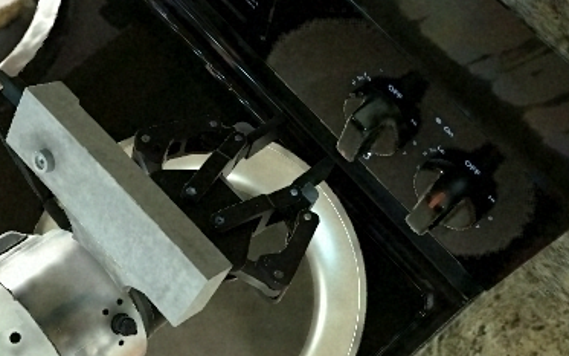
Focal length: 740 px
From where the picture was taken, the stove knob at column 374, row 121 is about 20 inches away.
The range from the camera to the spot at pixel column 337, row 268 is 27 inches.
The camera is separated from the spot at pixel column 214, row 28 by 30 inches.
